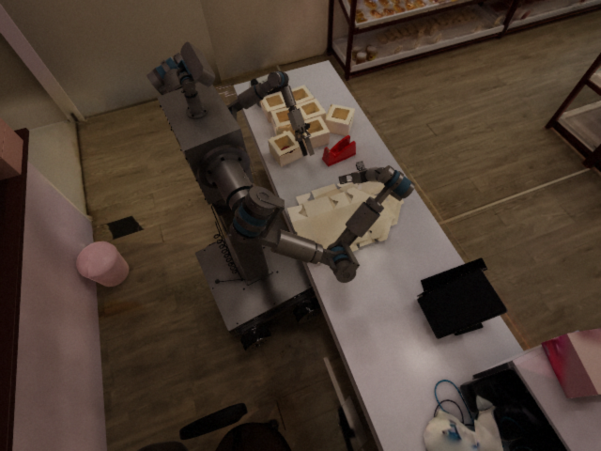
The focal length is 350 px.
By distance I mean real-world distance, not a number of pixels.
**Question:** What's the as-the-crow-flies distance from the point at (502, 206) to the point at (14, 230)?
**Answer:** Close to 3.01 m.

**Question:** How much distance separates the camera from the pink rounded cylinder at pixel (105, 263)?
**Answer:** I'd say 2.24 m.

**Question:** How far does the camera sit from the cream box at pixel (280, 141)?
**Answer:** Maybe 1.80 m.

